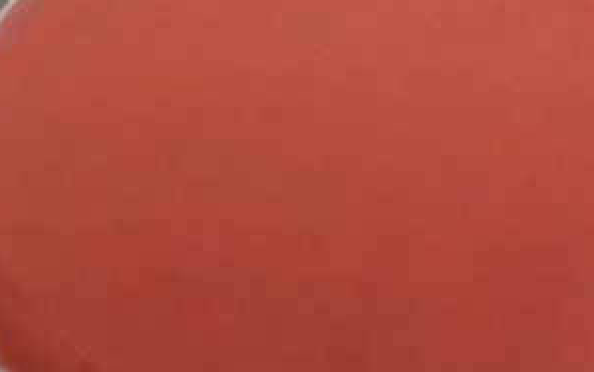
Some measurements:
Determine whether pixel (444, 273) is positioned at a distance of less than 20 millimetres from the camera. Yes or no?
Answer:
No
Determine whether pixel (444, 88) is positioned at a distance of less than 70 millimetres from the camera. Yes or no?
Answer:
Yes
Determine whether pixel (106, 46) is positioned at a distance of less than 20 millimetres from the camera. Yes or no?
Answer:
No
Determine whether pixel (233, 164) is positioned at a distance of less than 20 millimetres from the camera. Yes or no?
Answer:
No
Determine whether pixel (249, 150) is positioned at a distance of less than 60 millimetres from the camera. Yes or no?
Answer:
Yes
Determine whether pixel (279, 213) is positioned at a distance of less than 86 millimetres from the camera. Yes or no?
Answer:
Yes
